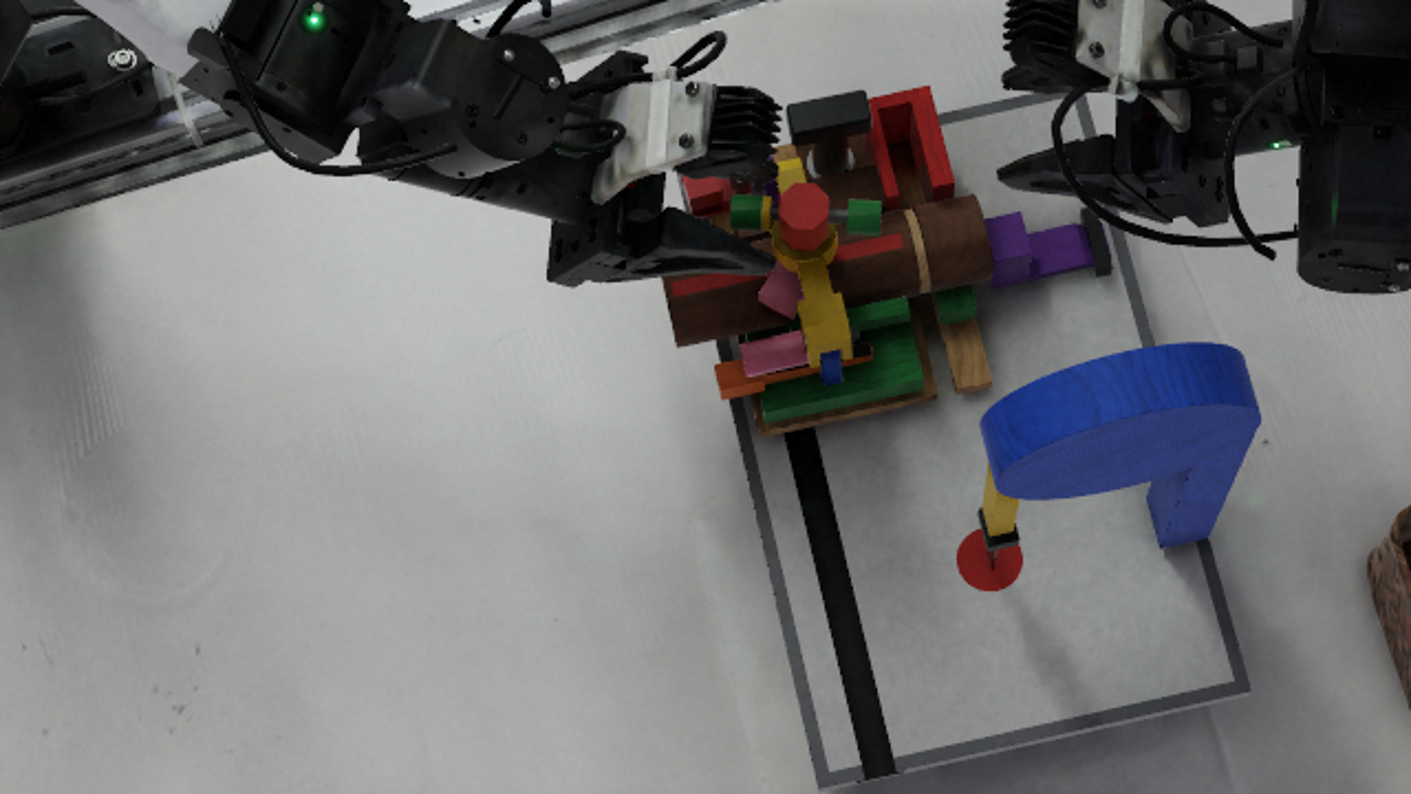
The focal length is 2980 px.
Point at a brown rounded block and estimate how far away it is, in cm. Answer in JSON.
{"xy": [953, 237], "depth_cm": 152.1}
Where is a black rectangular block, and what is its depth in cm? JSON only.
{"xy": [852, 115], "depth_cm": 151.1}
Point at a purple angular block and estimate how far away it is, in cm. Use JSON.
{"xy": [1019, 248], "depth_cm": 153.2}
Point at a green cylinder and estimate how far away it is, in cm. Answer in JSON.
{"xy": [854, 219], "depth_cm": 144.6}
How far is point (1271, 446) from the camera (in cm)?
161.9
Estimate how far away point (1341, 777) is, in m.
1.56
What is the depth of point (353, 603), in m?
1.62
